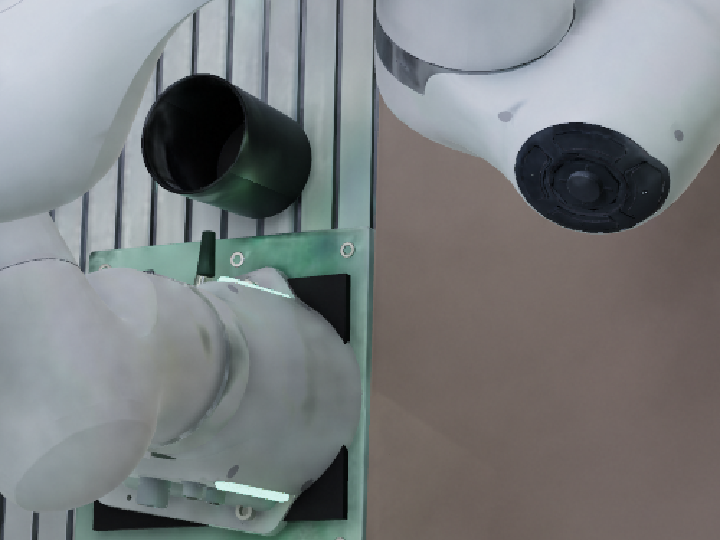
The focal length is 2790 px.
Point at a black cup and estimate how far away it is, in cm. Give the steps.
Position in the image: (200, 138)
Edges: (148, 110), (303, 188)
Size in the image = sqrt((303 - 148)^2 + (188 - 110)^2) = 174 px
Physical size: about 12.7 cm
Depth = focal length * physical size / size in the image = 2790 * 12.7 / 174 = 203.6 cm
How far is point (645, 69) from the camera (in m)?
1.287
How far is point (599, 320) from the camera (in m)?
1.699
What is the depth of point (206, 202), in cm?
196.7
